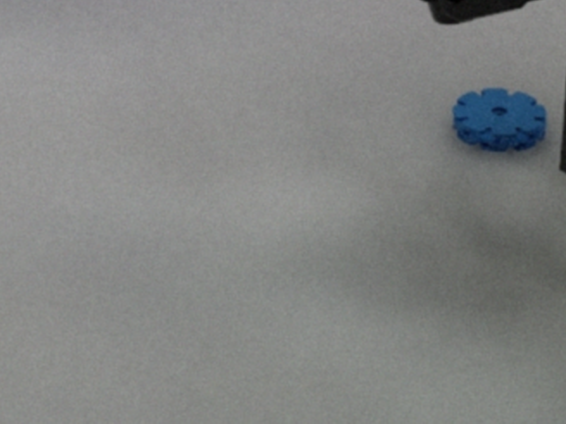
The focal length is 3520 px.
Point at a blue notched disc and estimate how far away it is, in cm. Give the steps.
Location: (484, 104)
Opposite edges: (452, 112), (546, 112)
Size in the image = 546 - 452 = 94 px
True size ≈ 3.4 cm
Depth = focal length * true size / size in the image = 3520 * 3.4 / 94 = 127.3 cm
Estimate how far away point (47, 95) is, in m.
1.257
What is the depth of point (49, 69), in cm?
127.3
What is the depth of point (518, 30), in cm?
131.9
